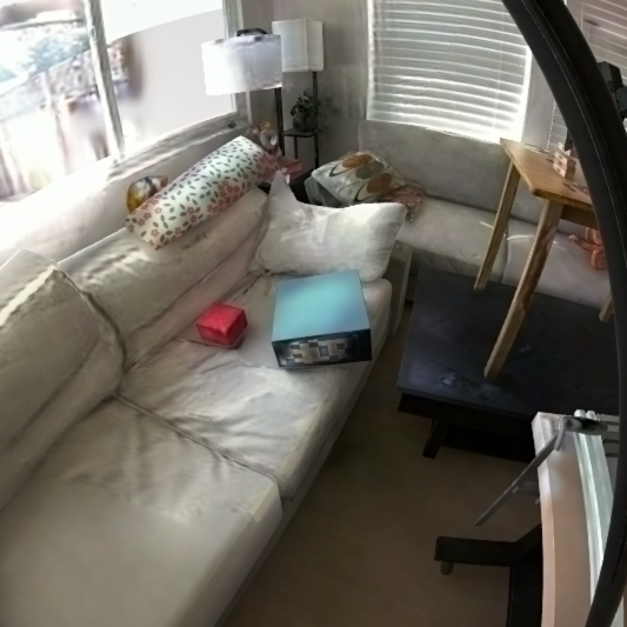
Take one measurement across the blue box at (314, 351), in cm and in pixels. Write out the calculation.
True size ≈ 26.3 cm
Edge pixels: (276, 358), (371, 342)
Size in pixels = sqrt((371 - 276)^2 + (358 - 342)^2) = 96 px
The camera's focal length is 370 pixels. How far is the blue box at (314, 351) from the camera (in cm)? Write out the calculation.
Distance from the camera = focal length * true size / size in pixels = 370 * 26.3 / 96 = 101.4 cm
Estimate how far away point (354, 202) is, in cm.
157.9
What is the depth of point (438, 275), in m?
1.28
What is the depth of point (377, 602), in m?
0.85
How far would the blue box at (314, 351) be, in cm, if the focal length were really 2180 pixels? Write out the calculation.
Distance from the camera = focal length * true size / size in pixels = 2180 * 26.3 / 96 = 597.2 cm
